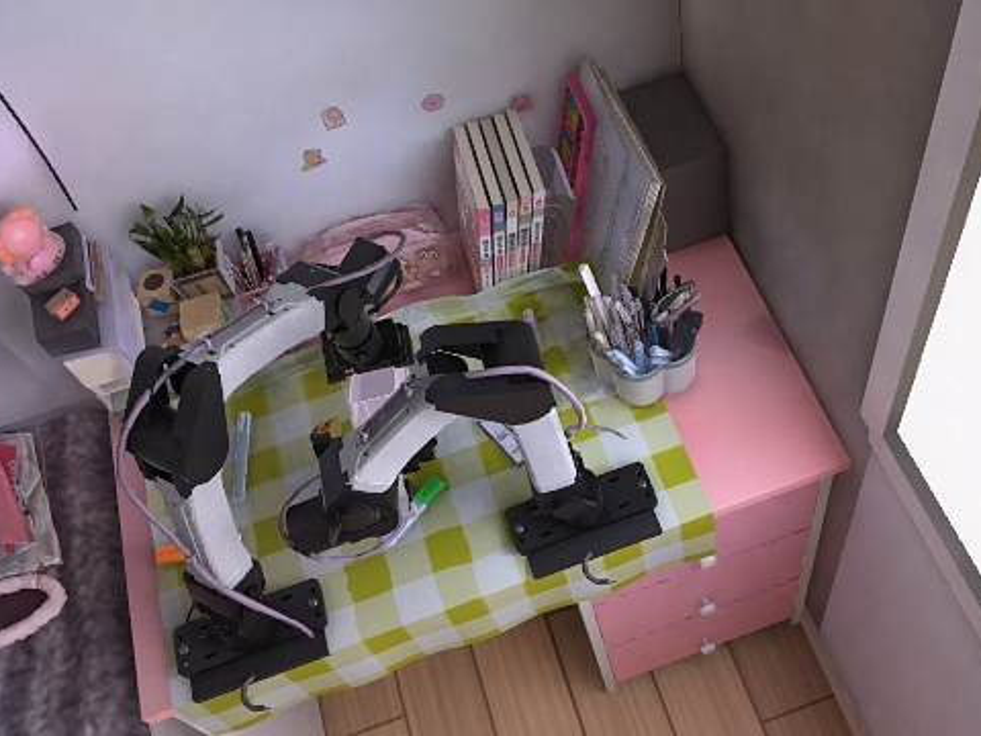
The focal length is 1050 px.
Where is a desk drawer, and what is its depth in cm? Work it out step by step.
Pixel: (773, 567)
Edges: (598, 629), (805, 553)
Span in pixels = sqrt((805 - 598)**2 + (629 - 553)**2) = 221 px
Physical span ~ 36.1 cm
Depth = focal length * physical span / span in pixels = 1050 * 36.1 / 221 = 171.5 cm
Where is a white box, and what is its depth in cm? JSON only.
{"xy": [117, 366], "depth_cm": 140.7}
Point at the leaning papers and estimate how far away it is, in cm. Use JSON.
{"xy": [608, 148], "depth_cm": 141.8}
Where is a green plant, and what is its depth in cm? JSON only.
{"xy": [203, 274], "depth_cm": 148.3}
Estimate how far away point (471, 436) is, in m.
1.494
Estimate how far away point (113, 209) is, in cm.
143.5
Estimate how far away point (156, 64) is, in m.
1.277
